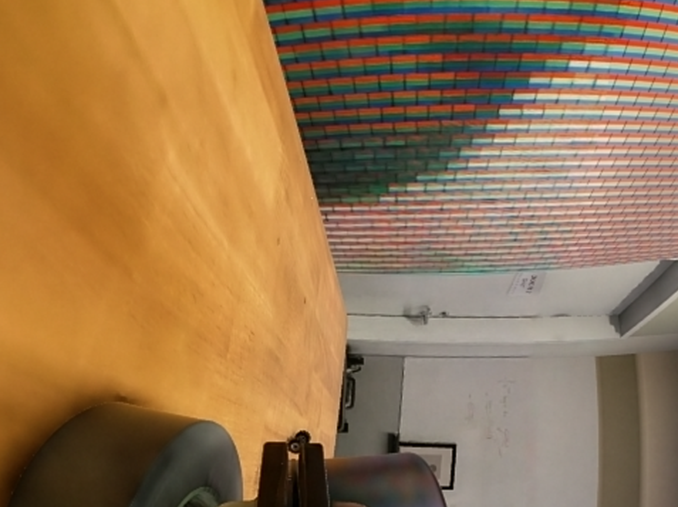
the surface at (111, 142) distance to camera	6.9 inches
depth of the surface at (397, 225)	46.0 inches
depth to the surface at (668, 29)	22.3 inches
